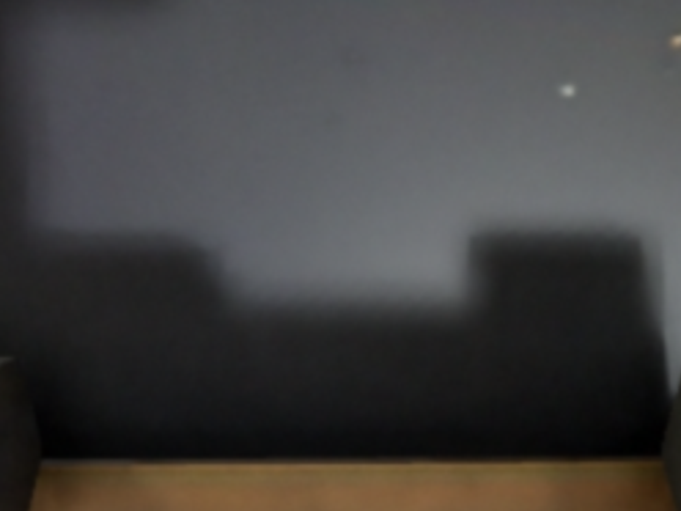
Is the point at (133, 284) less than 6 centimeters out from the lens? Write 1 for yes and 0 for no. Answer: 0
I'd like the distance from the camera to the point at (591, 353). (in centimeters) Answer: 9.0 centimeters
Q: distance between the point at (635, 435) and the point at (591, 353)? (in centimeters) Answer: 1.1 centimeters
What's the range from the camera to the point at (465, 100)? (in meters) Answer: 0.090 meters
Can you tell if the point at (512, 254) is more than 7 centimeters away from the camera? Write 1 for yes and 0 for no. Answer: 1
